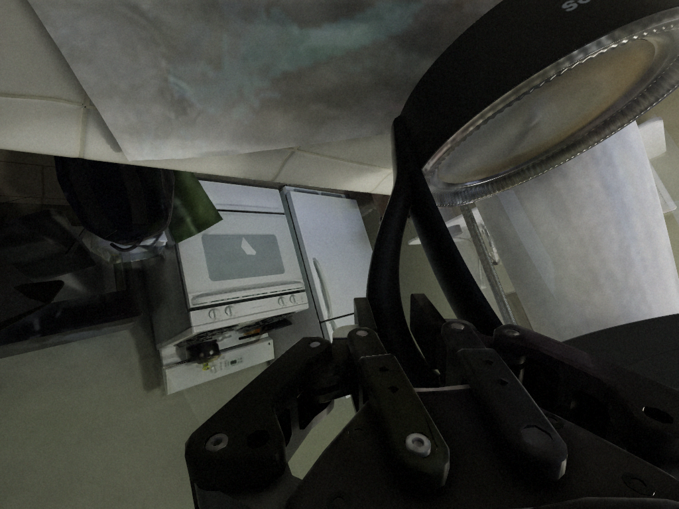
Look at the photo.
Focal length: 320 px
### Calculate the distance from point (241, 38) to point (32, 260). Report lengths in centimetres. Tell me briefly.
Measured in 3D, the distance from point (241, 38) to point (32, 260) is 174.8 cm.

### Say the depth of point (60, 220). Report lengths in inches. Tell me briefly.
Along the camera's viewing axis, point (60, 220) is 45.3 in out.

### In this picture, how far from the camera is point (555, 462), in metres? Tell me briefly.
The depth of point (555, 462) is 0.062 m.

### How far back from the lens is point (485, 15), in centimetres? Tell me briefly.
From where the picture was taken, point (485, 15) is about 13.9 cm away.

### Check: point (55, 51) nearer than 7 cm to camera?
No

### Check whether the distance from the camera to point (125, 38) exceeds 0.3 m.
No

